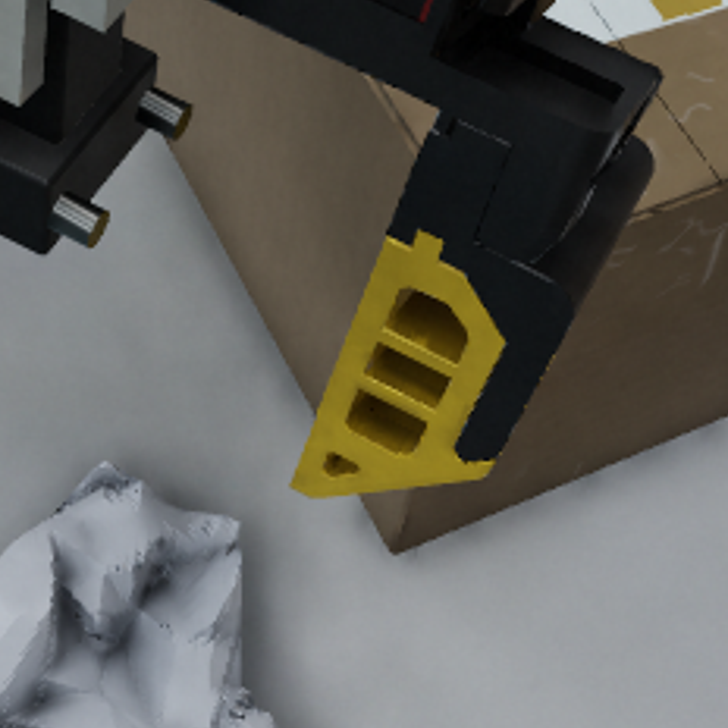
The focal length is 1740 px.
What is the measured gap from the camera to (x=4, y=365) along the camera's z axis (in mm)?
481

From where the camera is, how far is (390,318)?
23.2 centimetres

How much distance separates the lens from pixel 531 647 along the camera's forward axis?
460 millimetres

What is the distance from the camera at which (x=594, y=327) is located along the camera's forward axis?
39.9 cm

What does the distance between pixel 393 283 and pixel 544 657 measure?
254 mm

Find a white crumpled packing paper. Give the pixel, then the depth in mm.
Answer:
(73,713), 417 mm

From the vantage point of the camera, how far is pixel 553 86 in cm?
21.6

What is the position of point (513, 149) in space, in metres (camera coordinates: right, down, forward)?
(0.017, -0.025, 0.203)

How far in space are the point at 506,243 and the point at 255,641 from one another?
25.9cm

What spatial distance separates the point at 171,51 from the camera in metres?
0.490

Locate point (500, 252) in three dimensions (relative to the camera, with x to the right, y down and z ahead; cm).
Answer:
(1.7, -1.4, 21.2)

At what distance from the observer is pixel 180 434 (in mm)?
477

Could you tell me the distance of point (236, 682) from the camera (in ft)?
1.394
